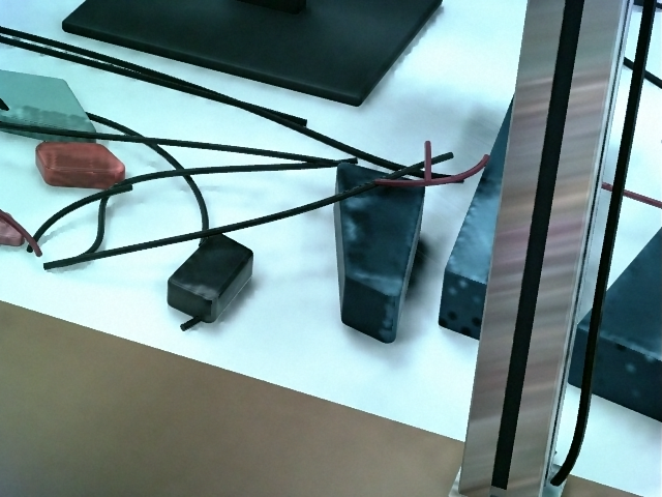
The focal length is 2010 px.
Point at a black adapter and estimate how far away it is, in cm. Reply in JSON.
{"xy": [204, 284], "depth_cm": 110.6}
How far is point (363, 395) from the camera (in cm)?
106.4
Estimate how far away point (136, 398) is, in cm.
104.0
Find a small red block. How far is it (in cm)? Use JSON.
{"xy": [89, 171], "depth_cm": 120.2}
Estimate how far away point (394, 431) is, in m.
1.033
